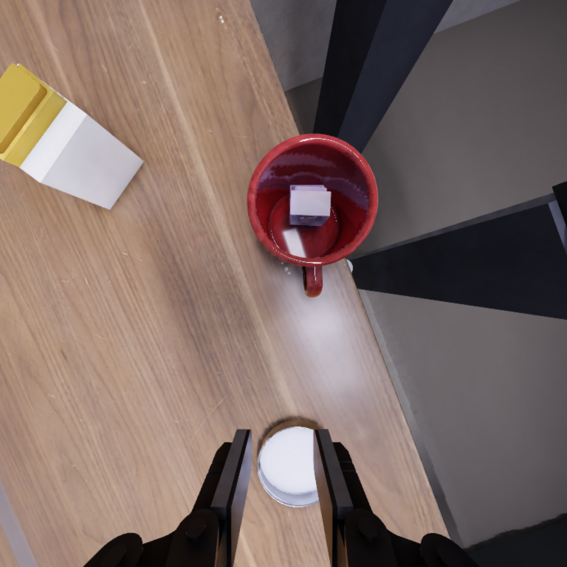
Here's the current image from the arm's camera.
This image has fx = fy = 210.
**In this image, is the purple toy brick at column 313, row 211 over 400 mm away from the camera? Answer yes or no.**
no

**What distance is the surface at column 330, row 167 from the camera at?**
169 mm

**Tell me the distance from the viewpoint to the red cup at column 302, row 244.**
220 mm

**Depth estimate for the surface at column 445, row 388, please.**
1099 mm

**I'm wondering how far the white block at column 91, row 156 is from the purple toy brick at column 313, row 211.**
200 mm

**ok so the surface at column 411, row 444 and the white block at column 91, row 156, which one is further away from the camera in this shot**
the surface at column 411, row 444

**Give me the range from the camera to the surface at column 162, row 18.**
223 mm

**Tell me the distance from the viewpoint to the surface at column 498, row 425.**
1099 mm

